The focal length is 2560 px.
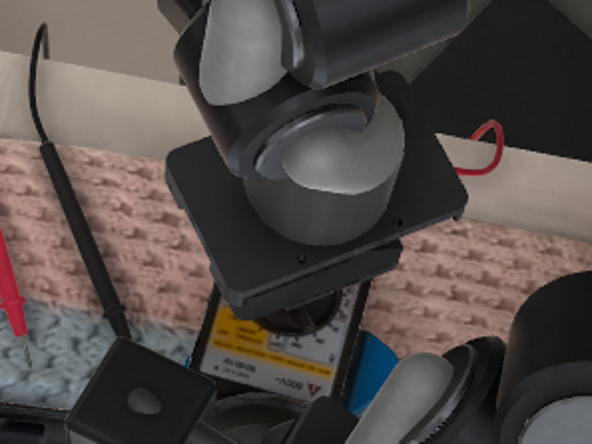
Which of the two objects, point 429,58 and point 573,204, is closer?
point 573,204

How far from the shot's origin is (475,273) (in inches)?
43.96

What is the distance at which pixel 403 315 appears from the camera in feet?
3.642

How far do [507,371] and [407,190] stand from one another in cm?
18.0

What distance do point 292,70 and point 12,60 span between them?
32.8 centimetres

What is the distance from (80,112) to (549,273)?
0.715 feet

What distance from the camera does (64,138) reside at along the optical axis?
44.38 inches

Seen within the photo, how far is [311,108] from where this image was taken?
0.854 metres

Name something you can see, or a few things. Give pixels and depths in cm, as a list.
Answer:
- black meter test probe [74,212]: 110.4 cm

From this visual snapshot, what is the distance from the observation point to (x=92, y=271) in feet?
3.600

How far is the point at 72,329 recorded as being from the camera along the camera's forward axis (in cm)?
109.9

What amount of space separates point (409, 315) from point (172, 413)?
224mm

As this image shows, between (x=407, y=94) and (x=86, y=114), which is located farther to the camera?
(x=86, y=114)

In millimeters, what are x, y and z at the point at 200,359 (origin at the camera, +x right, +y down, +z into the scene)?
(-39, 56, 1045)

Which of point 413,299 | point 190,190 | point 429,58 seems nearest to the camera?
point 190,190

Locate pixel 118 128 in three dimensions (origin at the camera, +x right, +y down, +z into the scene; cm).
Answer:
(-7.8, -4.1, 113.0)

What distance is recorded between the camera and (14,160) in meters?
1.118

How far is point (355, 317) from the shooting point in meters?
1.061
